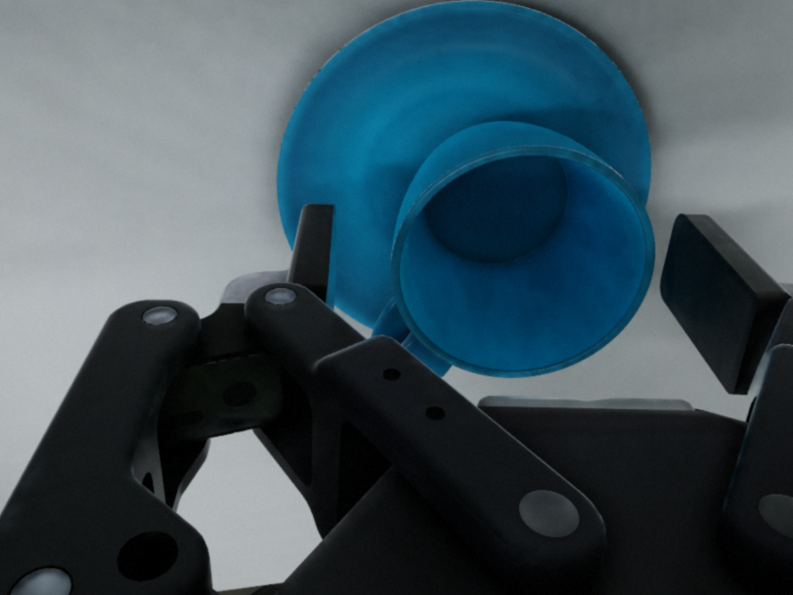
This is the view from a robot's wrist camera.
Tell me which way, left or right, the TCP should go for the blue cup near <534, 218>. From what I can see, right.
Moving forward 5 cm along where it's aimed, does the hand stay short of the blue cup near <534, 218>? No.
